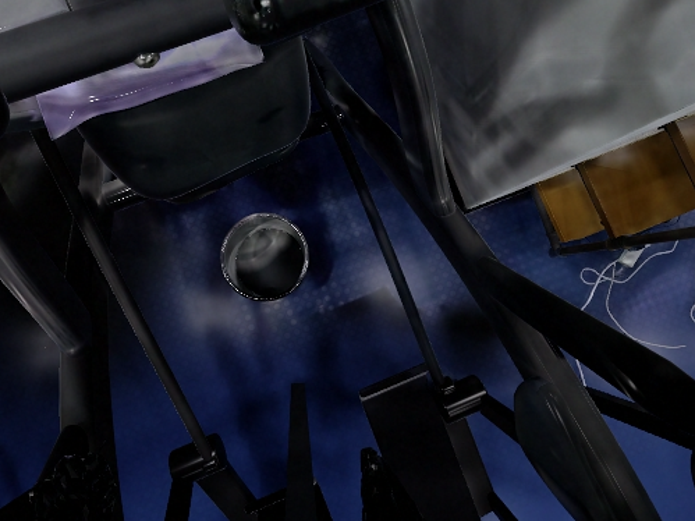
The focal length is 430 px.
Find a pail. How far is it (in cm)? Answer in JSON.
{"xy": [277, 269], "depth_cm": 141.2}
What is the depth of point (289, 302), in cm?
140.8
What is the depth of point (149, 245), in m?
1.400
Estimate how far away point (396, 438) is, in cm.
105.1
